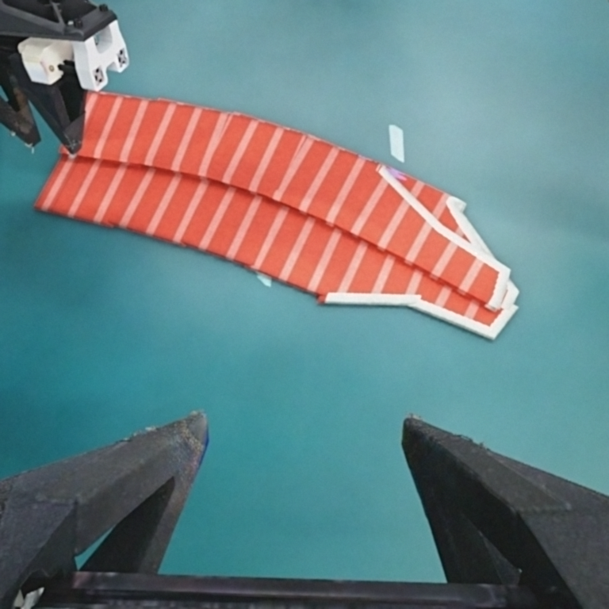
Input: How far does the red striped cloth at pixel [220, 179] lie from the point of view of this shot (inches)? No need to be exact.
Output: 16
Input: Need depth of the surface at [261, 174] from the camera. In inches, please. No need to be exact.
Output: 16
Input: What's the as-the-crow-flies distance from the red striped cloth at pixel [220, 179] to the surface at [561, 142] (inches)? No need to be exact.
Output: 13
